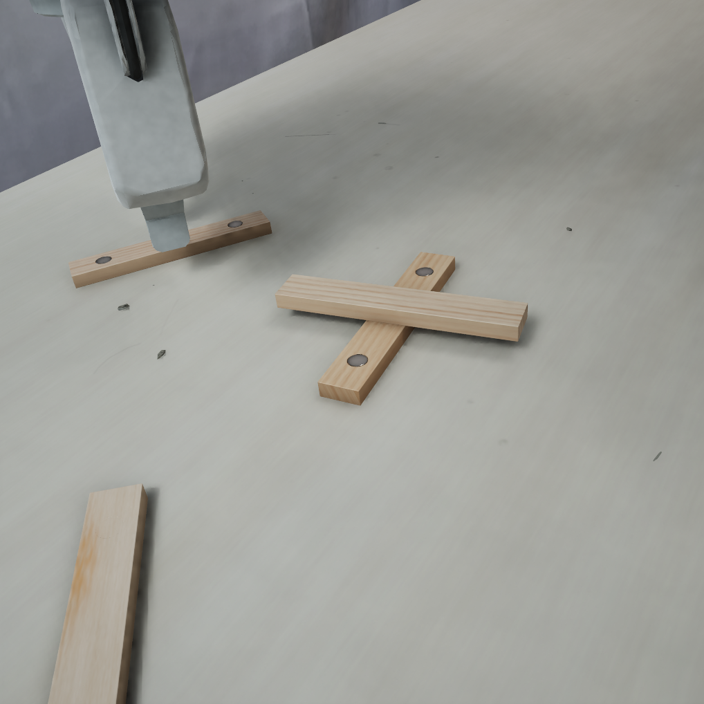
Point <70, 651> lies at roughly 7.7 inches from the camera.
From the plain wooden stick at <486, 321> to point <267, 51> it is 27.5 inches.
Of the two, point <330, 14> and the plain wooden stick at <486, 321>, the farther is point <330, 14>.
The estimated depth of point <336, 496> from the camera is 9.5 inches.
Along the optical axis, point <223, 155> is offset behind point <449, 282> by 6.6 inches.
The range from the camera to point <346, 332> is 12.5 inches.
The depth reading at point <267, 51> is 34.5 inches.
